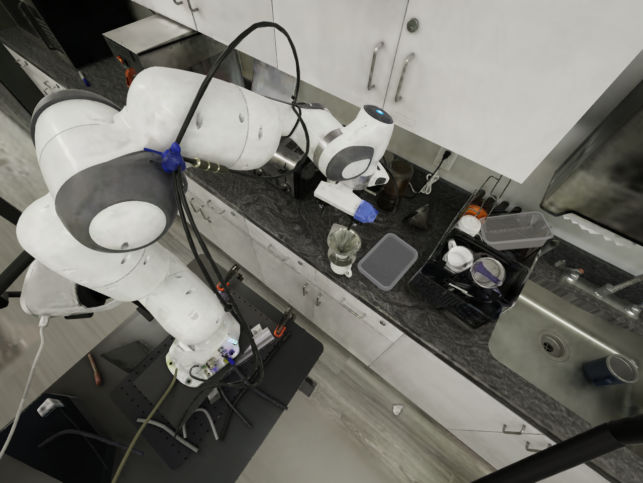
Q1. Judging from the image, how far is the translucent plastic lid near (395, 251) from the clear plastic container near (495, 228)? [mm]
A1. 357 millimeters

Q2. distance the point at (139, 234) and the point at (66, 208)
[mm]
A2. 61 millimeters

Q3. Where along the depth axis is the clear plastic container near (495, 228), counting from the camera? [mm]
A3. 1011 millimeters

